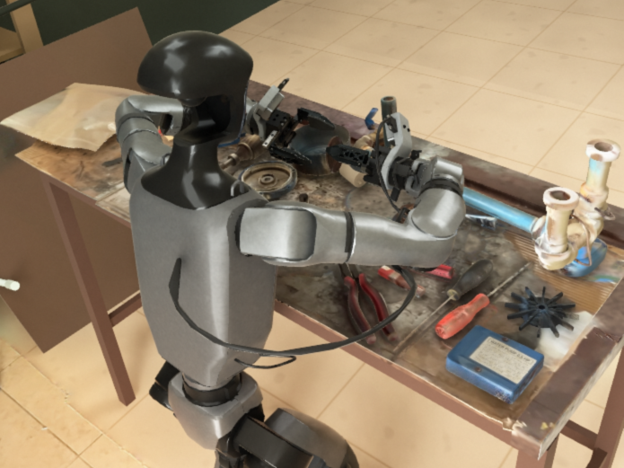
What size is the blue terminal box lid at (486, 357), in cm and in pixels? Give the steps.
Actual size ~ 10.3 cm
Edge pixels: (458, 342), (530, 381)
Size in the image = sqrt((530 - 458)**2 + (381 - 342)**2) = 82 px
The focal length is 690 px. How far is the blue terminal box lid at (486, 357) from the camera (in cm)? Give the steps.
Distance = focal length * actual size / size in the image = 690 * 10.3 / 82 = 86.7 cm
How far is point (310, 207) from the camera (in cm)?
84.2
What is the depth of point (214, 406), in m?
1.06
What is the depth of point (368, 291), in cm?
105.4
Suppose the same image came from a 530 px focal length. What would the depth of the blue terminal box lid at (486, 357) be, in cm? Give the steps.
Distance = focal length * actual size / size in the image = 530 * 10.3 / 82 = 66.6 cm
